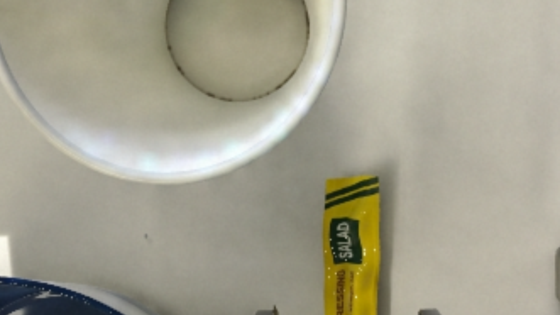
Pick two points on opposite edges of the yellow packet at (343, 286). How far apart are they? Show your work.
True size ~ 2.4 cm
Edge pixels: (325, 286), (376, 286)
Size in pixels = 376 - 325 = 51 px
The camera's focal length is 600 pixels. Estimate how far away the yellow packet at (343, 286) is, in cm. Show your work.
Depth = focal length * true size / size in pixels = 600 * 2.4 / 51 = 28.2 cm
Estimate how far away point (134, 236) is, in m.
0.271
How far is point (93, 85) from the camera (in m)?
0.181
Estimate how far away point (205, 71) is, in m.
0.249
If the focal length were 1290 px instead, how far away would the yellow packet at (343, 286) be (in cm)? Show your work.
Depth = focal length * true size / size in pixels = 1290 * 2.4 / 51 = 60.7 cm
